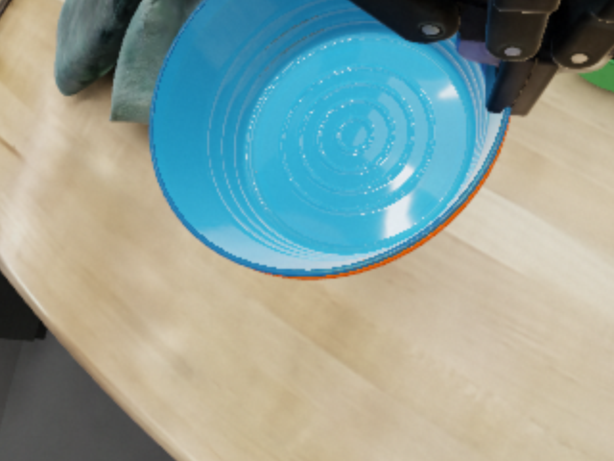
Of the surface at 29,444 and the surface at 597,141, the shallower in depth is the surface at 597,141.
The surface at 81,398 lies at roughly 1.502 metres from the camera.
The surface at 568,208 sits 0.239 metres from the camera.
